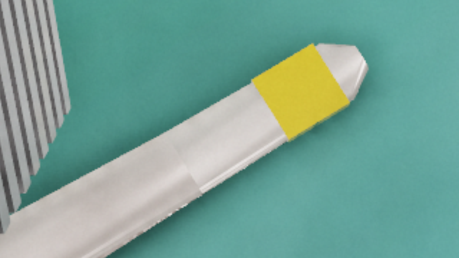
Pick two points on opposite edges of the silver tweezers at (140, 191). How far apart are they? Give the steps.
Actual size ≈ 1.0 cm
Opposite edges: (119, 157), (159, 221)
Apparent size = √((159 - 119)² + (221 - 157)²) = 75 px
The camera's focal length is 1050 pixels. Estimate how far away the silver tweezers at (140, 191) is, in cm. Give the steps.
Depth = focal length × actual size / apparent size = 1050 × 1.0 / 75 = 14.0 cm
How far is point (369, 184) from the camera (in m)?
0.148
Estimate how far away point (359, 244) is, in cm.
14.8
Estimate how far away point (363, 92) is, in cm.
14.9
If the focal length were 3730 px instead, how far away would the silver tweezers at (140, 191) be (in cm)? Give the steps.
Depth = focal length × actual size / apparent size = 3730 × 1.0 / 75 = 49.7 cm
